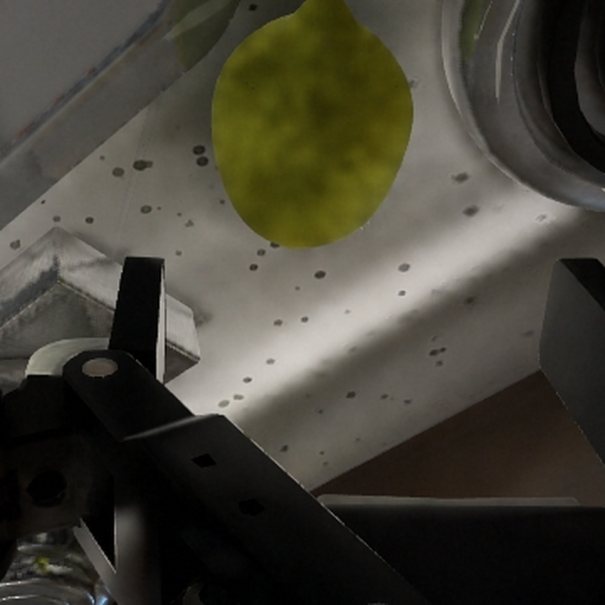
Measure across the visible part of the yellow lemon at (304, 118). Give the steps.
Real size ~ 4.3 cm
Edges: (249, 35), (371, 218)
Apparent size = sqrt((371 - 249)**2 + (218 - 35)**2) = 220 px
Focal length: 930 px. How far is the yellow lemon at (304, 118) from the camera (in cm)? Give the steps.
Distance = focal length * real size / apparent size = 930 * 4.3 / 220 = 18.2 cm
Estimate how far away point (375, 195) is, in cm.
18.0
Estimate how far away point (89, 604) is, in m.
0.21
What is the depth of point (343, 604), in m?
0.08
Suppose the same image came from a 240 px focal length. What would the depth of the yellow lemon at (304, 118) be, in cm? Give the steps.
Distance = focal length * real size / apparent size = 240 * 4.3 / 220 = 4.7 cm
